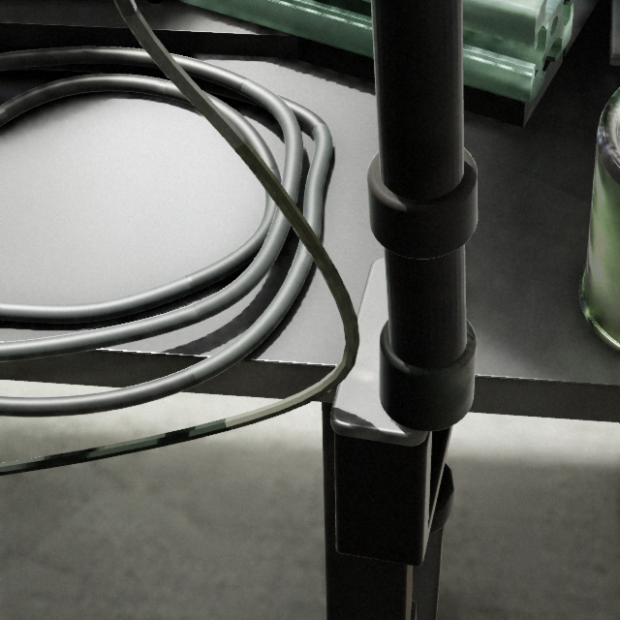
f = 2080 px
The depth at the cable coil at pixel [263, 242] is 25.9 inches.
From point [263, 232] to point [400, 285] it is 4.1 inches.
Comparing how far point [215, 534] and point [400, 285] are from the camera, the farther is point [215, 534].
Out of point [149, 396] and point [577, 506], the one further from the camera is point [577, 506].
distance from point [577, 506] to the cable coil at pixel [263, 242] is roughly 45.3 inches
